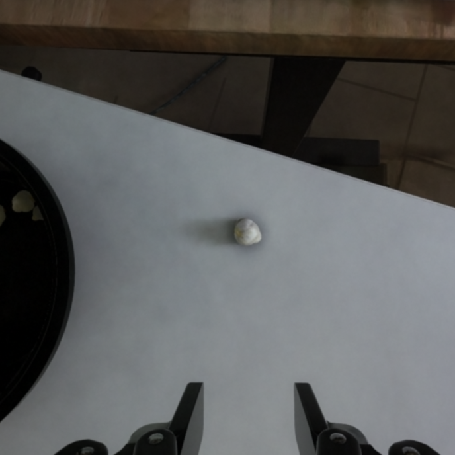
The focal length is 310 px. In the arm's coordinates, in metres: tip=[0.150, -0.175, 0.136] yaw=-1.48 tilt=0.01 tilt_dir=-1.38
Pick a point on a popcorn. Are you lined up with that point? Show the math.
Popcorn: pixel (26, 199)
Spot straight below the gripper: (247, 345)
Error right in the picture ~ -0.148 m
Error up in the picture ~ 0.098 m
Picture right, in the arm's axes = (cos(yaw), sin(yaw)) = (cos(-1.48), sin(-1.48)) = (0.091, -0.996)
Picture up, in the arm's axes = (-sin(yaw), cos(yaw)) = (0.996, 0.091)
Move = error right * picture right + error up * picture up = -0.148 * (0.091, -0.996) + 0.098 * (0.996, 0.091) = (0.084, 0.156) m
New position = tip + move = (0.150, -0.175) + (0.084, 0.156) = (0.234, -0.019) m
Length of the move = sqrt(0.084**2 + 0.156**2) = 0.177 m
Lined up (within 0.02 m)? 0.177 >= 0.02, so no
